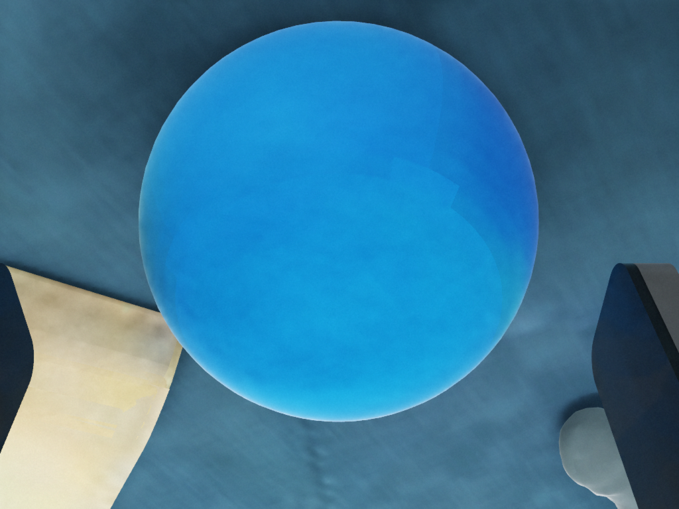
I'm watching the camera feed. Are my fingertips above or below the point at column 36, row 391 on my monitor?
The fingertips appear above the point at column 36, row 391 in the photo.

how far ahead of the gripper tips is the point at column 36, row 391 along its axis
21 mm along the approach axis.

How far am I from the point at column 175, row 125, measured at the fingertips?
31 mm, roughly.

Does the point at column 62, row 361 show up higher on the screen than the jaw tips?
No.

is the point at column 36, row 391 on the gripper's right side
No

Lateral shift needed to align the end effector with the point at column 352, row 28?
Looks like 6 mm to the right.

